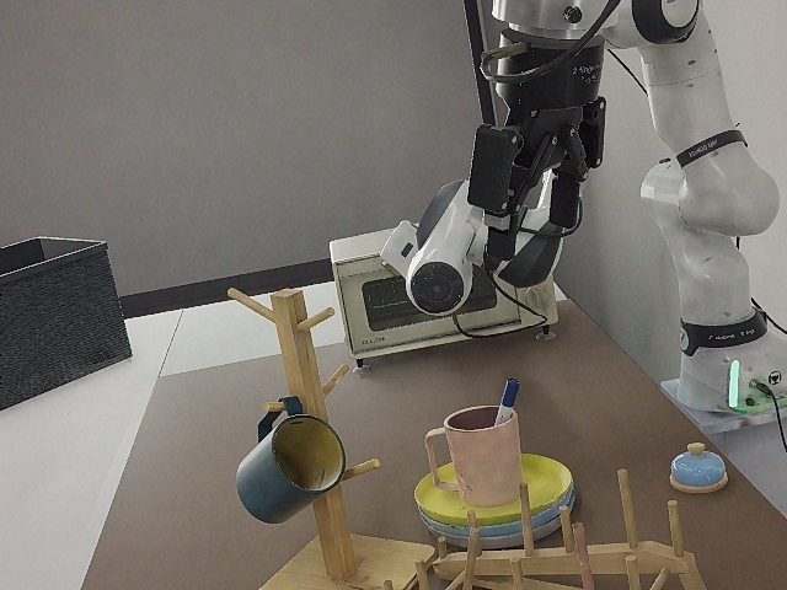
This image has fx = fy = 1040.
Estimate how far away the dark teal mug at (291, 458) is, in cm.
107.5
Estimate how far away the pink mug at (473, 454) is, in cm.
126.1
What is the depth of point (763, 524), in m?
1.125
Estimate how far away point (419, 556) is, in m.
1.156
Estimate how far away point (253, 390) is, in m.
1.799
